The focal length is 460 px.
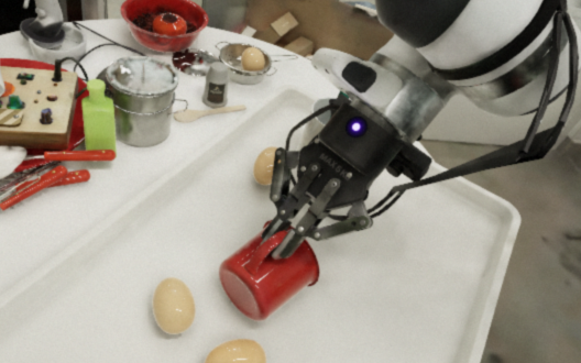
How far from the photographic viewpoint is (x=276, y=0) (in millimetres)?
1233

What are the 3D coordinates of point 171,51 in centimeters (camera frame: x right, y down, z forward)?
(-22.5, -24.5, 84.8)

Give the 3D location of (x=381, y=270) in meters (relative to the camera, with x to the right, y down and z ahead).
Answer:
(0.121, 0.118, 0.627)

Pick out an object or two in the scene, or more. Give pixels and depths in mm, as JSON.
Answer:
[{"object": "egg", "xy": [181, 301], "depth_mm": 479}, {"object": "red cup", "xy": [260, 281], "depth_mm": 480}]

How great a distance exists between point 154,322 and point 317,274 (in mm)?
188

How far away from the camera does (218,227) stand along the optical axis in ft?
2.000

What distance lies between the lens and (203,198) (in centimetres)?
63.6

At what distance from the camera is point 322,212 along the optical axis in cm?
47.2

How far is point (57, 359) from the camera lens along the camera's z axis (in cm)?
45.2

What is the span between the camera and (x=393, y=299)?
0.599 meters

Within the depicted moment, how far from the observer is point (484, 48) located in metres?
0.332

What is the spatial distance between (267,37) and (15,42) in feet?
1.896

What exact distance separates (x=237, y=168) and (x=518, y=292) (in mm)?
1351

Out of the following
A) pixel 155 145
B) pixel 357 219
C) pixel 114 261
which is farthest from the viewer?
pixel 155 145

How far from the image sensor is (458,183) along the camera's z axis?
2.493ft

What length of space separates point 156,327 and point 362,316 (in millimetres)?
244

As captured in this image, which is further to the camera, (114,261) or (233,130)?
(233,130)

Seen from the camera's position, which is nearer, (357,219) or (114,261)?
(357,219)
